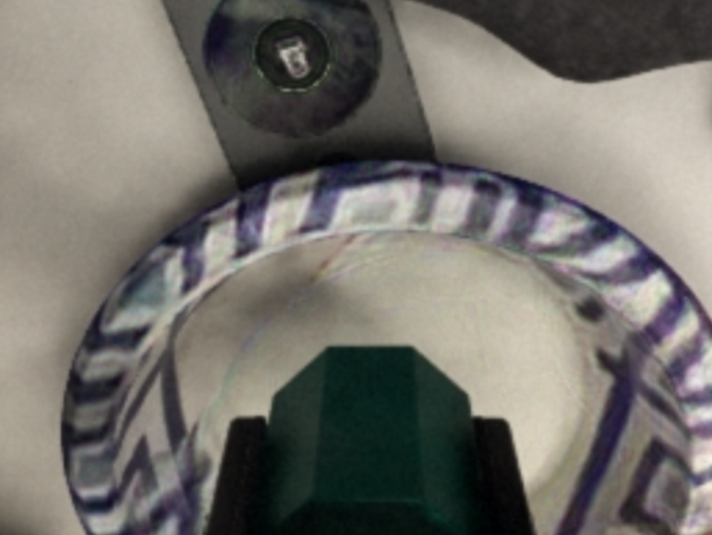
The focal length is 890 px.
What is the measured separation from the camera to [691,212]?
21.0 cm

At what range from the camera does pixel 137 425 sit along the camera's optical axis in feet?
0.698

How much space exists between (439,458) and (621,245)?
0.202ft

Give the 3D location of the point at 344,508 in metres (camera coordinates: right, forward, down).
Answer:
(-0.002, 0.131, 0.034)

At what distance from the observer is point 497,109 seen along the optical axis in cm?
20.0

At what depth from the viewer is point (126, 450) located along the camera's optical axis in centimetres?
21.1

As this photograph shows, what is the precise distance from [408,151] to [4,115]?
9.5 cm

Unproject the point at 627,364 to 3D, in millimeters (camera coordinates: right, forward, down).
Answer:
(64, 214, 22)

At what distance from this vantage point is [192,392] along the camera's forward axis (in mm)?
230

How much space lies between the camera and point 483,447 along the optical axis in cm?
14.8

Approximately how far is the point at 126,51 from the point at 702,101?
13.1 cm

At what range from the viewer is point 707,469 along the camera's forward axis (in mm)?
198

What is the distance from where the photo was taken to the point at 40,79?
0.201m

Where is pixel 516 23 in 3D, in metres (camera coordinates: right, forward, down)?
(0.028, 0.150, -0.042)

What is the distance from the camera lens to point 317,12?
0.595 feet

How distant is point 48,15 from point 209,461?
120 millimetres
